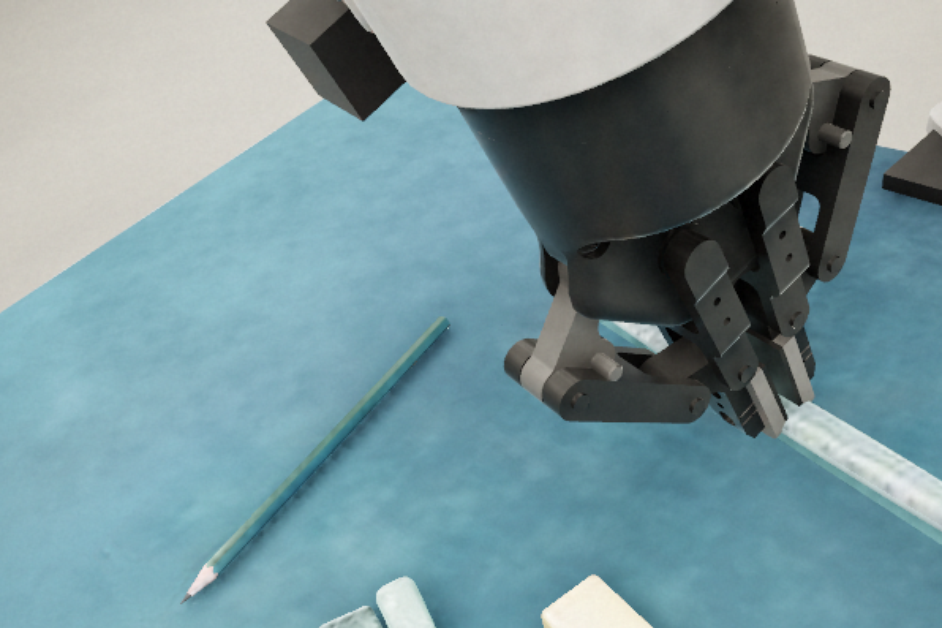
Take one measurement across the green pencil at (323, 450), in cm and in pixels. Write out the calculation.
Physical span ≈ 17.3 cm
Edges: (180, 604), (447, 318)
Span in the image = √((447 − 180)² + (604 − 318)²) = 391 px
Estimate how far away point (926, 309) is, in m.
0.425
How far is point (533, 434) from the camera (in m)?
0.416
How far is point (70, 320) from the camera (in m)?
0.549
